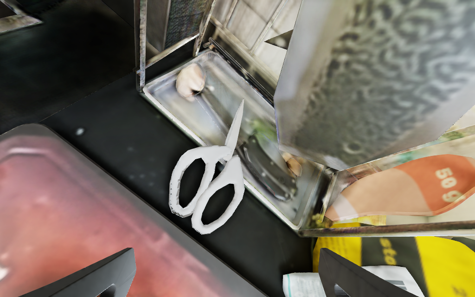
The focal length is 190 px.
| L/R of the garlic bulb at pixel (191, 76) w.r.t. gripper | Left. |
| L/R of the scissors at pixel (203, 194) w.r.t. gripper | Left. |
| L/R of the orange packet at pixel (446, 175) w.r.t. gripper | Right. |
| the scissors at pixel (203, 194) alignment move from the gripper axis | 0.036 m to the left, 0.026 m down. |
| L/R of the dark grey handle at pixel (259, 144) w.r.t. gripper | Right. |
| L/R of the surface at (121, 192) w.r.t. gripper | Left. |
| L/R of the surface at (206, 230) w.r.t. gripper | Left. |
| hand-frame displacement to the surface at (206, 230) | 0.031 m to the left, 0.064 m down, 0.113 m forward. |
